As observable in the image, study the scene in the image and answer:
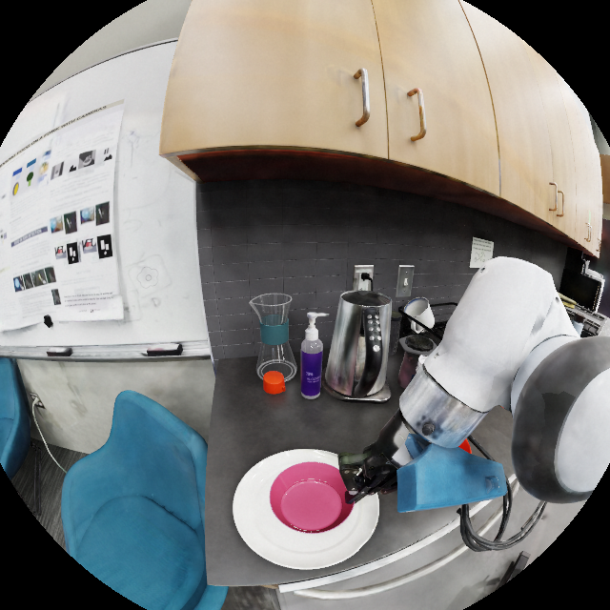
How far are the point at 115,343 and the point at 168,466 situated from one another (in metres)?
0.51

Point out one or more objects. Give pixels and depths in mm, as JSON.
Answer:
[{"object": "pink bowl", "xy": [325, 506], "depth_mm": 263}, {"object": "glass coffee maker", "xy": [275, 310], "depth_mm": 529}, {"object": "long curved bar", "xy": [395, 556], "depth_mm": 199}, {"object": "cabinet door", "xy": [530, 182], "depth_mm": 399}]

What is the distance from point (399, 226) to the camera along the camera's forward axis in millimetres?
673

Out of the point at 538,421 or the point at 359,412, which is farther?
the point at 359,412

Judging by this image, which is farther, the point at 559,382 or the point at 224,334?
the point at 224,334

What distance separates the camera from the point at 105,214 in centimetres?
54.9

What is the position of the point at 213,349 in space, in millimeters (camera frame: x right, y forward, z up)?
(-273, 667, -133)

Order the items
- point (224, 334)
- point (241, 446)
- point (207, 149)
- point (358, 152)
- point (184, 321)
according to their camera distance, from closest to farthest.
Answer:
point (207, 149)
point (358, 152)
point (241, 446)
point (224, 334)
point (184, 321)

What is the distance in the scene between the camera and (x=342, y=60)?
0.761 feet

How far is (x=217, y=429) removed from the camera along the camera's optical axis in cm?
42.6

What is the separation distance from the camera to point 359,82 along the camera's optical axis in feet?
0.83

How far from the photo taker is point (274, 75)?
0.23 meters

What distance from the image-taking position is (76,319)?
2.018ft

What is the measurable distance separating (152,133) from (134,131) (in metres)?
0.08

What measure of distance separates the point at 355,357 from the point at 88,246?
928 millimetres

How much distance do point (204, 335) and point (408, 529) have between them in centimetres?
81.8

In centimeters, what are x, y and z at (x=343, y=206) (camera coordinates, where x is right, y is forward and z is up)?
(10.7, 61.4, 27.4)

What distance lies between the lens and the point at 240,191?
0.54 metres
